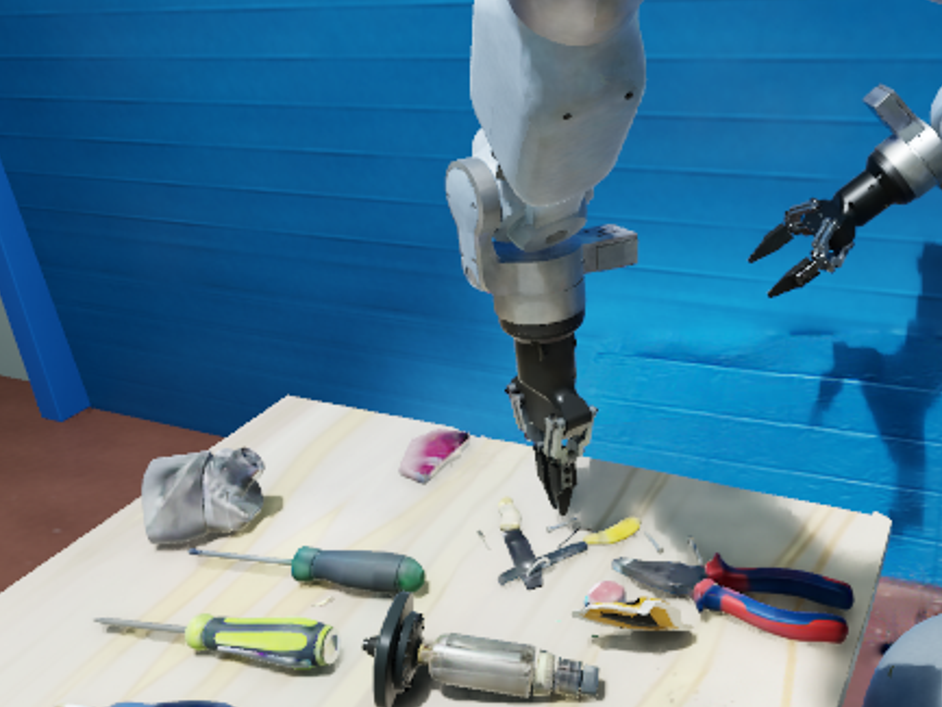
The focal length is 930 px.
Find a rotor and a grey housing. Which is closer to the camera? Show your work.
Rotor: at (453, 664), depth ≈ 64.8 cm
Grey housing: at (225, 492), depth ≈ 84.4 cm
Compare the depths: 64.8 < 84.4
Closer: rotor
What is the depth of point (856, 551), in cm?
78.3
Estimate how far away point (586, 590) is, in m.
0.760
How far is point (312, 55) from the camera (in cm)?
148.9
